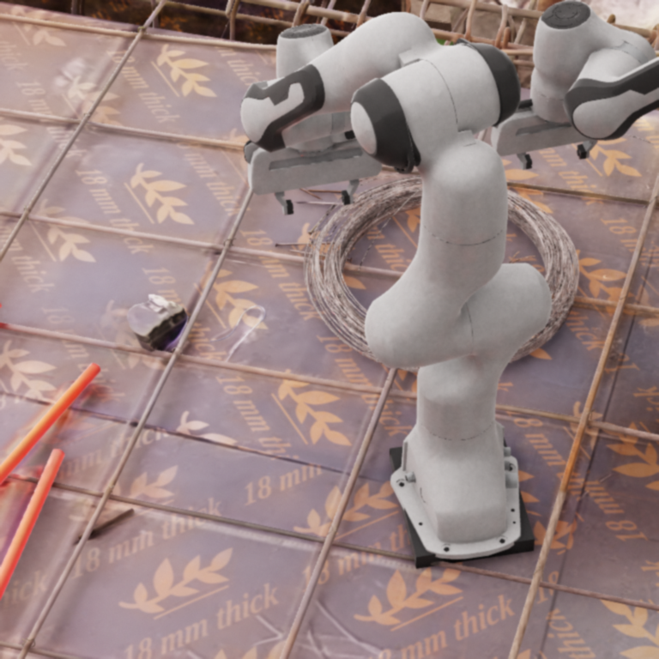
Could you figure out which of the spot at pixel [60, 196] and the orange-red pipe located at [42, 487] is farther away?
It's the spot at pixel [60, 196].

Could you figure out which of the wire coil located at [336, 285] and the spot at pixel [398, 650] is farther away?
It's the wire coil located at [336, 285].

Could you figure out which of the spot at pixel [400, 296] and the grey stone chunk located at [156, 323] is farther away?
It's the grey stone chunk located at [156, 323].

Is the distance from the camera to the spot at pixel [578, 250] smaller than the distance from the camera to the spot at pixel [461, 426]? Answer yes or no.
No.

